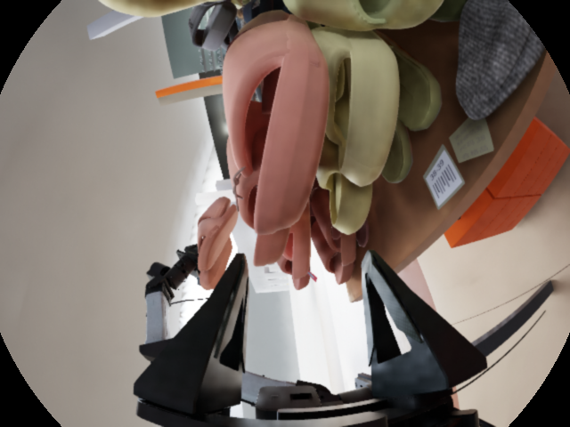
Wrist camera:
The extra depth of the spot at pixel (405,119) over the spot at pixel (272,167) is 9.5 cm.
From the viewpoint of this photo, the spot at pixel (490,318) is 55.3 cm away.
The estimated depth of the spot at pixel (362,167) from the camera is 11.4 cm.
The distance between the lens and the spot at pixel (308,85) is 7.4 cm.
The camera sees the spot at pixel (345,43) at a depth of 9.9 cm.
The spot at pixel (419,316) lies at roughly 6.1 cm from the camera.
